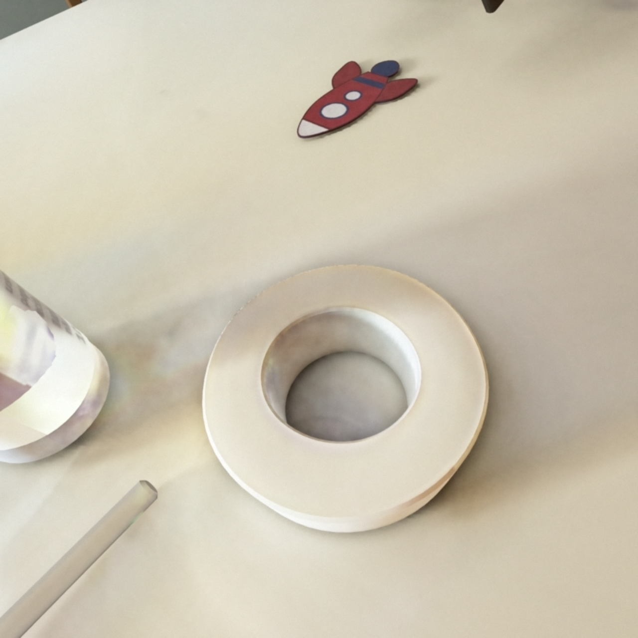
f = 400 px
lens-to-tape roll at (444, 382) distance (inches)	4
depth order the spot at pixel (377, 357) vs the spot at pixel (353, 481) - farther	spot at pixel (377, 357)
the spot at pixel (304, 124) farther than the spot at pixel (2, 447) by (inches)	3
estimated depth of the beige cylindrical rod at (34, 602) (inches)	4
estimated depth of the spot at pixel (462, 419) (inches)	4
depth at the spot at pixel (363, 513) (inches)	3
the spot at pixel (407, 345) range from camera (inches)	4
